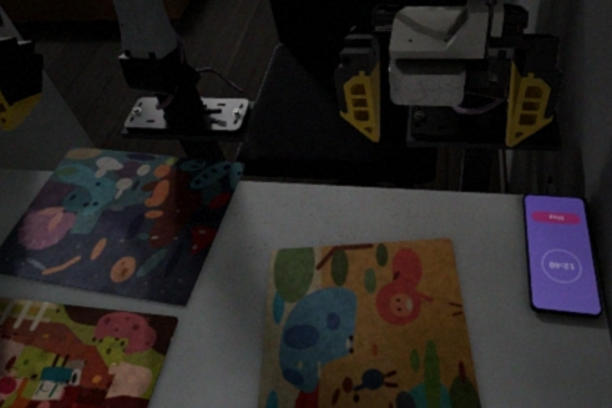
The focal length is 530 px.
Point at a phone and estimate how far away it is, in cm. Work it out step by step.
Position in the image: (559, 270)
Opposite edges: (526, 257), (591, 249)
Size in the image = sqrt((591 - 526)^2 + (257 - 249)^2) = 65 px
True size ≈ 7.6 cm
Distance = focal length * true size / size in the image = 530 * 7.6 / 65 = 62.0 cm
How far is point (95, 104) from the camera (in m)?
2.142
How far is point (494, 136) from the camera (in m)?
0.744
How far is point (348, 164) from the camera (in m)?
1.164
